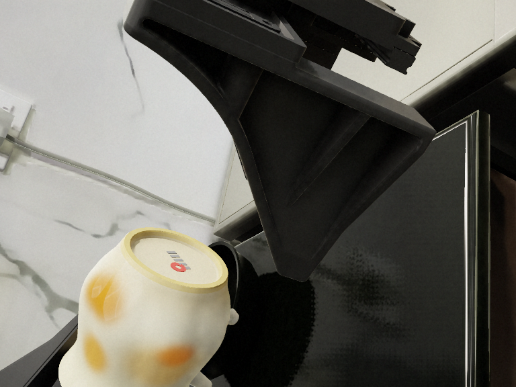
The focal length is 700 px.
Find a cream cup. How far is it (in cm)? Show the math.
Location: (146, 334)
Edge pixels: (78, 307), (230, 307)
Size in pixels = 230 - 78 = 152 px
Actual size ≈ 6.3 cm
Distance from the camera = focal length * actual size / size in pixels = 700 * 6.3 / 152 = 29.0 cm
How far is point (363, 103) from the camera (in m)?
0.210
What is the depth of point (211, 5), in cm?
18.8
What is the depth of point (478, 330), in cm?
49.4
